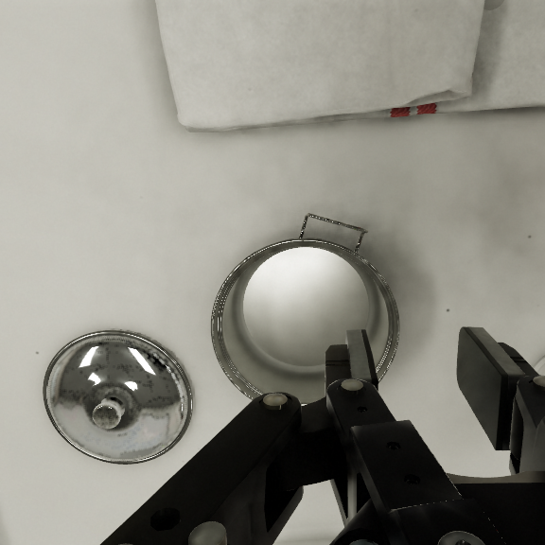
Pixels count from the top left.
pointing at the steel pot lid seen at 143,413: required horizontal and vertical move
Give it in centimetres. Leave out the unit. Positive means right and down. [-13.6, 9.5]
Of pixel 5,531 and pixel 7,173, which is nearer to your fingertips? pixel 7,173
Is pixel 376,319 within a radius of 9 centimetres around the gripper fingertips? no
Quick check: fingertips to the steel pot lid, along the approach axis, how far? Give it in centimetres. Leave out the unit. 12.0
